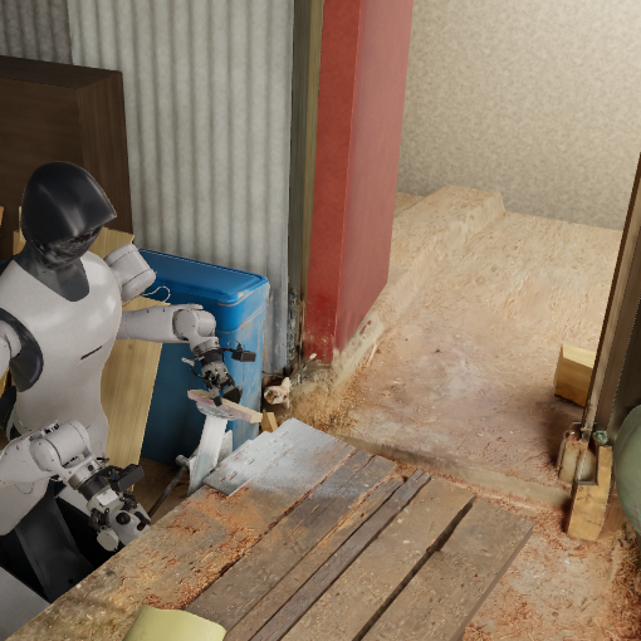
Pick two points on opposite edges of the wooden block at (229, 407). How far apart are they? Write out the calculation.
Real size ≈ 22.3 cm
Edges: (188, 390), (261, 420)
Apparent size = √((261 − 188)² + (420 − 390)²) = 79 px
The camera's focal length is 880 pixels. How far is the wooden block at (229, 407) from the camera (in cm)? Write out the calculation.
Distance = focal length × real size / apparent size = 880 × 22.3 / 79 = 248.4 cm
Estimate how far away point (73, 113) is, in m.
3.126
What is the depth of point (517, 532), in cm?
221.2
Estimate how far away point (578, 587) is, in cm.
304.6
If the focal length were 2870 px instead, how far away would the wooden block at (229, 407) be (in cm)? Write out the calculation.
Distance = focal length × real size / apparent size = 2870 × 22.3 / 79 = 810.1 cm
